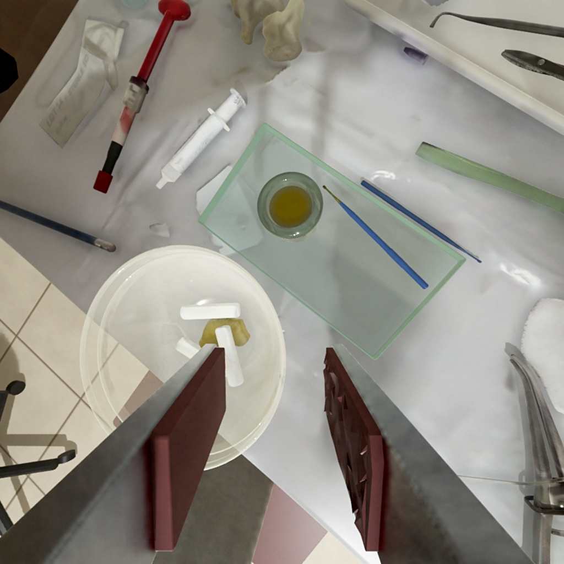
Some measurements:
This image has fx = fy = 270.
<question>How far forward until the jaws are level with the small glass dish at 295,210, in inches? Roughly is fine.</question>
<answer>3 in</answer>
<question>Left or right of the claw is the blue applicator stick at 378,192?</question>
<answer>Right</answer>
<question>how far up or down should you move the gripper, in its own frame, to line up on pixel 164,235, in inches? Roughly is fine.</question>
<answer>Up 2 in</answer>
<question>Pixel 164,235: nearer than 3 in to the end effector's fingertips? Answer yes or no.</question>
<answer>No</answer>
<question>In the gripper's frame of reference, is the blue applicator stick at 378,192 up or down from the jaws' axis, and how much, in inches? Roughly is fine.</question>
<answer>Up 3 in</answer>
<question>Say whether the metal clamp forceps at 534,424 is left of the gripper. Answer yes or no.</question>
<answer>No</answer>
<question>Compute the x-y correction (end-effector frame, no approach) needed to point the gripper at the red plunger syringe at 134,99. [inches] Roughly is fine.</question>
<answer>Left 4 in, up 6 in</answer>
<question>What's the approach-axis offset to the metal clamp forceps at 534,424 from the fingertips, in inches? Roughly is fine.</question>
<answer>2 in</answer>
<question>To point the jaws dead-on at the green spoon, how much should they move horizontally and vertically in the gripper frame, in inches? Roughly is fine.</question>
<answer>Right 6 in, up 3 in</answer>
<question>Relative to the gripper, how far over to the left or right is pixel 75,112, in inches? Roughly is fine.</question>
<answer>Left 6 in</answer>
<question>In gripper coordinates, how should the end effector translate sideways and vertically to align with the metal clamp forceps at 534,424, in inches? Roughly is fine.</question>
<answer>Right 6 in, down 2 in</answer>
